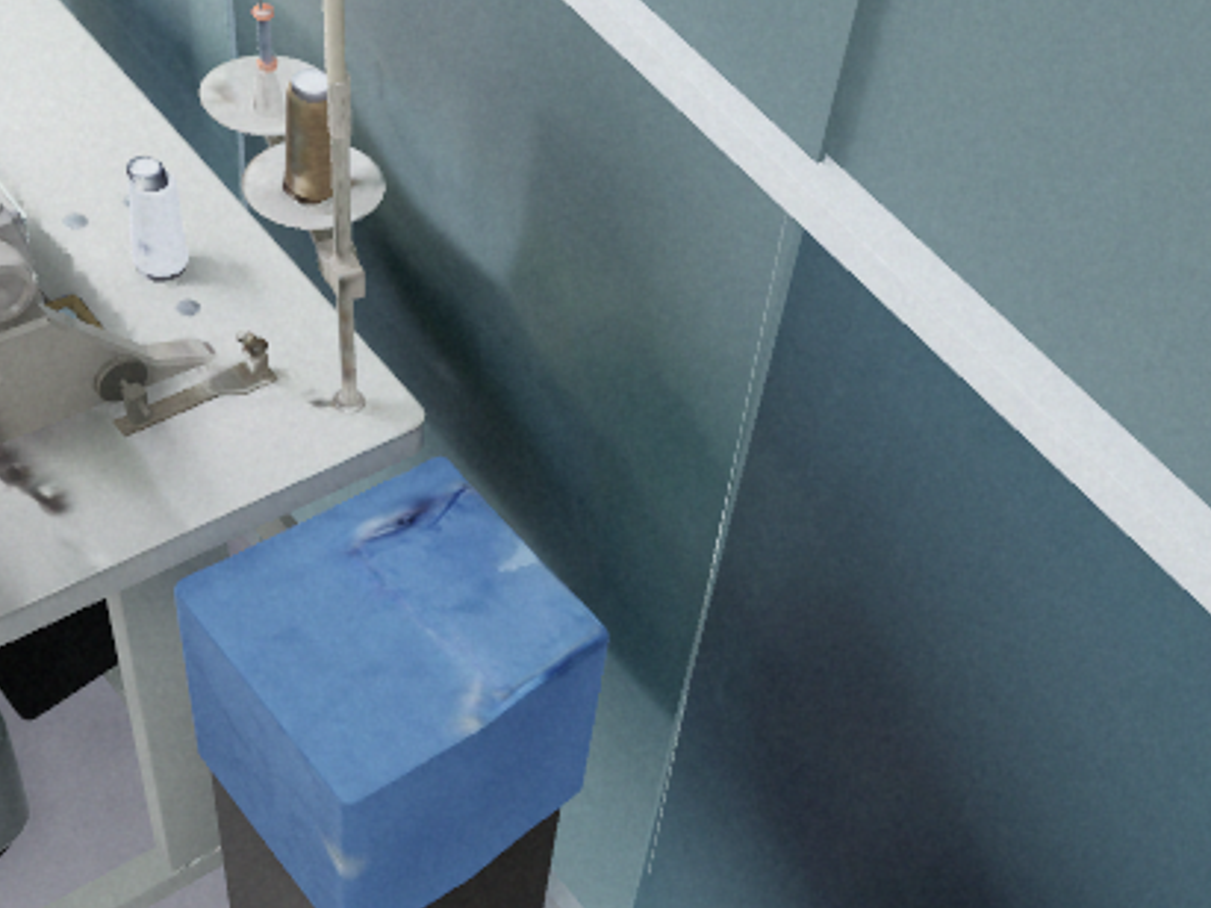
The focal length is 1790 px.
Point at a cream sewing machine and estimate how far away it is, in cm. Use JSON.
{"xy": [36, 358], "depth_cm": 159.7}
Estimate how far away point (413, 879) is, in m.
1.758
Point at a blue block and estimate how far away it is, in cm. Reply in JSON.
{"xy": [357, 676], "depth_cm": 163.0}
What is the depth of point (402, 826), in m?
1.653
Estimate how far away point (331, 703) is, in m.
1.608
